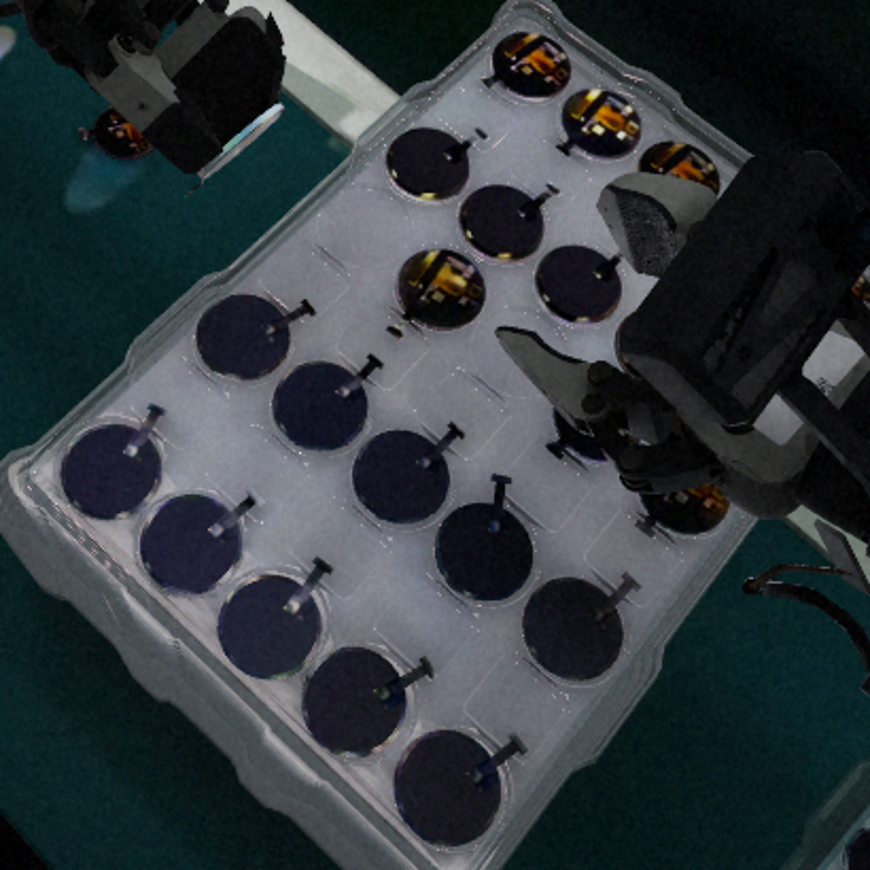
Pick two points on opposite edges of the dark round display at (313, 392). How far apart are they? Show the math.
True size ~ 4.4 cm
Endpoints: (280, 380), (366, 411)
Size in the image = sqrt((366 - 280)**2 + (411 - 380)**2) = 91 px
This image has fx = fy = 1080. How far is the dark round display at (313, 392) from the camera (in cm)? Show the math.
Depth = focal length * true size / size in the image = 1080 * 4.4 / 91 = 52.2 cm
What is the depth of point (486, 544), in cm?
49.5
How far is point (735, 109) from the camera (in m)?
0.808
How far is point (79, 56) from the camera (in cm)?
41.4
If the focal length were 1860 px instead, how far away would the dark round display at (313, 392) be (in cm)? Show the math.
Depth = focal length * true size / size in the image = 1860 * 4.4 / 91 = 89.9 cm
